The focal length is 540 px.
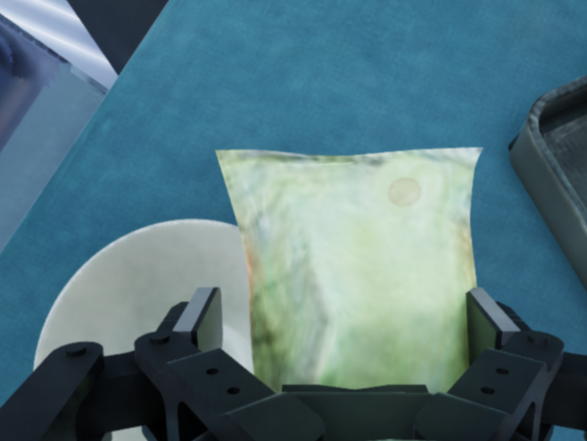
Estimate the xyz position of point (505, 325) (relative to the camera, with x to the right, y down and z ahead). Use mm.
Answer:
(57, 28, 142)

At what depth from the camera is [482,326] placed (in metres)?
0.149

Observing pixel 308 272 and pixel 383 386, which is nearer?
pixel 383 386

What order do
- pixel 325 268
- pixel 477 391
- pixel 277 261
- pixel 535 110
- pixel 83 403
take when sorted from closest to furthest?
pixel 477 391 < pixel 83 403 < pixel 325 268 < pixel 277 261 < pixel 535 110

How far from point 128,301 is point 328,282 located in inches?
5.51

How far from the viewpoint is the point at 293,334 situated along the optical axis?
0.157 meters

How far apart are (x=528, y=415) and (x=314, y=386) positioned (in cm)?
4.5

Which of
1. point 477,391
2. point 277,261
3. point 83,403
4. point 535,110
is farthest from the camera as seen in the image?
point 535,110

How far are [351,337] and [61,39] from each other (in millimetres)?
731

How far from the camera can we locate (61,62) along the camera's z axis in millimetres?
503

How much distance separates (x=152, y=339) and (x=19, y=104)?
0.429 meters

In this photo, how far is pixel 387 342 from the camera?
143 millimetres

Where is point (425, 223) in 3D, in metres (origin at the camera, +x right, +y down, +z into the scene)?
(0.042, 0.001, 0.170)

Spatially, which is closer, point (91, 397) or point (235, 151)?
point (91, 397)

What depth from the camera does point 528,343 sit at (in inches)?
5.07

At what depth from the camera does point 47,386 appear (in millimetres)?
113

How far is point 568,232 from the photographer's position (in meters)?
0.259

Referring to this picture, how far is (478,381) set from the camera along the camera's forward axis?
0.335 feet

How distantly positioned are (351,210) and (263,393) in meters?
0.081

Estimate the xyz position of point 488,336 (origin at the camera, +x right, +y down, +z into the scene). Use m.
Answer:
(0.053, 0.031, 0.144)

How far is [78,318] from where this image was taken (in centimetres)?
23.3

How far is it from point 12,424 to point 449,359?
11.2 centimetres
